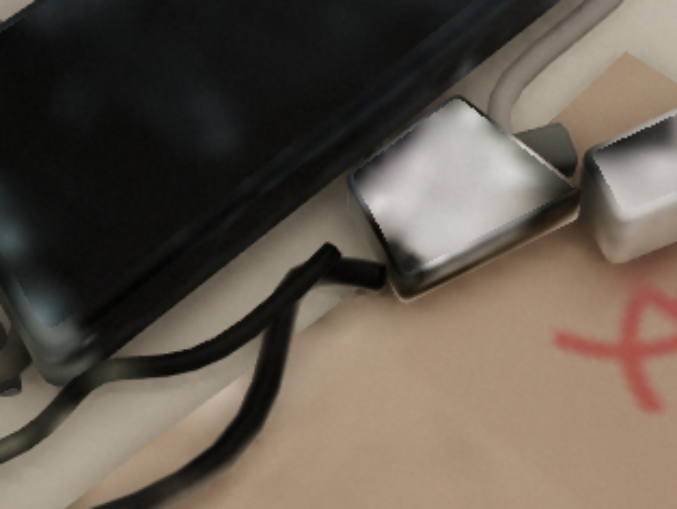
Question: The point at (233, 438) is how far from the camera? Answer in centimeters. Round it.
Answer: Approx. 84 centimeters.

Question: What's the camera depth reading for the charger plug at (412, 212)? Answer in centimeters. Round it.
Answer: Approx. 86 centimeters.

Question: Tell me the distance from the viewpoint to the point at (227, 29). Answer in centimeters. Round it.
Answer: Approx. 87 centimeters.

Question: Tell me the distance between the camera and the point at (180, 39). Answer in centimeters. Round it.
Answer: Approx. 87 centimeters.

